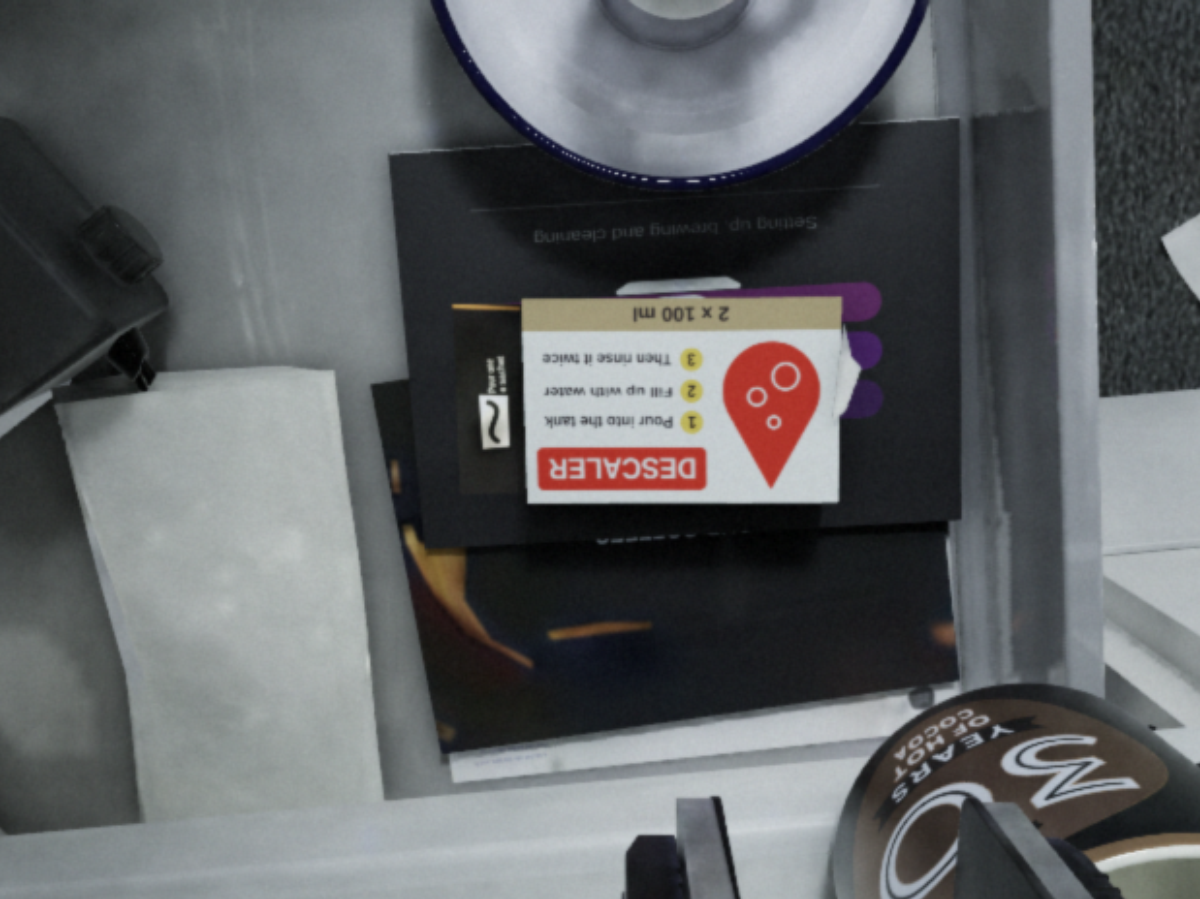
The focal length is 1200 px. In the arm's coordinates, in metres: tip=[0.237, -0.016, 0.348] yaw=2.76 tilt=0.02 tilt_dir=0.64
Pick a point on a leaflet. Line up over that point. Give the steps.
Leaflet: pixel (791, 619)
Where the gripper would land: (707, 494)
Offset right in the picture ≈ 0.035 m
Offset up in the picture ≈ -0.050 m
Picture right, in the arm's axes = (cos(yaw), sin(yaw)) = (cos(2.76), sin(2.76)) = (-0.928, 0.372)
Picture up, in the arm's axes = (-sin(yaw), cos(yaw)) = (-0.372, -0.928)
Move = offset right * picture right + offset up * picture up = 0.035 * (-0.928, 0.372) + (-0.050) * (-0.372, -0.928) = (-0.014, 0.059) m
New position = tip + move = (0.237, -0.016) + (-0.014, 0.059) = (0.223, 0.043) m
Distance to move = sqrt((-0.014)^2 + 0.059^2) = 0.061 m
Lined up before the move (within 0.02 m)? 0.061 >= 0.02, so no
